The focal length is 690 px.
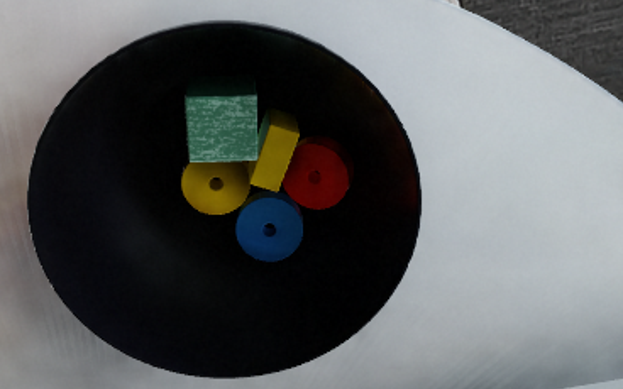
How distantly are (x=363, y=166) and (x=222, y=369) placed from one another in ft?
0.397

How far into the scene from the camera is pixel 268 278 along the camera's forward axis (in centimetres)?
37.5

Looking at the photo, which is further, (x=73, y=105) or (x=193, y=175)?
(x=193, y=175)

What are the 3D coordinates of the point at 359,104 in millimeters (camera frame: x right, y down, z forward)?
(22, -42, 323)

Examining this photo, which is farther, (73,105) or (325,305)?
(325,305)

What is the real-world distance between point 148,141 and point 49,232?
6.9 centimetres

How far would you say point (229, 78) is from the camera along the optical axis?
33.1 cm

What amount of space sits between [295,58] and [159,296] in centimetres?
14.2

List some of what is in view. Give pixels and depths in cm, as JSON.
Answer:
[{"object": "red disc", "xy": [325, 181], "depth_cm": 34.5}, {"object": "green block", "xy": [234, 102], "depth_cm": 30.9}, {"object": "blue wheel", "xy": [281, 203], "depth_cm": 35.5}, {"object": "yellow block", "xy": [273, 159], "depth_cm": 32.9}]

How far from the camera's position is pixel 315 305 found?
358 mm

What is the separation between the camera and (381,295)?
32.9 centimetres

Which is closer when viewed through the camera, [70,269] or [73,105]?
[73,105]

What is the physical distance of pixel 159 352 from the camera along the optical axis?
13.23 inches

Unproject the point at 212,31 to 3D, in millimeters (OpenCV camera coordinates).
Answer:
(-44, -72, 299)

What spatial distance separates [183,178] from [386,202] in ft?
0.331

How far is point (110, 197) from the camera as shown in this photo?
35.0 cm

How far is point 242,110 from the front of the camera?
31.2cm

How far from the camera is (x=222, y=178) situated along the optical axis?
0.346 meters
